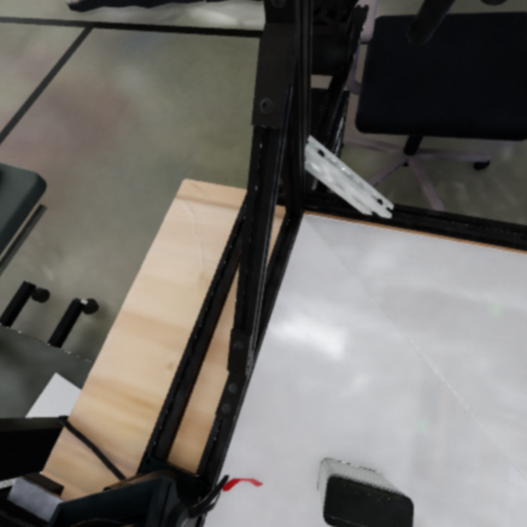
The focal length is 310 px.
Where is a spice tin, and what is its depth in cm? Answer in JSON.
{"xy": [358, 490], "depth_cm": 21.4}
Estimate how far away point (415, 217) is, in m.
0.355
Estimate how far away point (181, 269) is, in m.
0.401
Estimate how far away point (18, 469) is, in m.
0.512
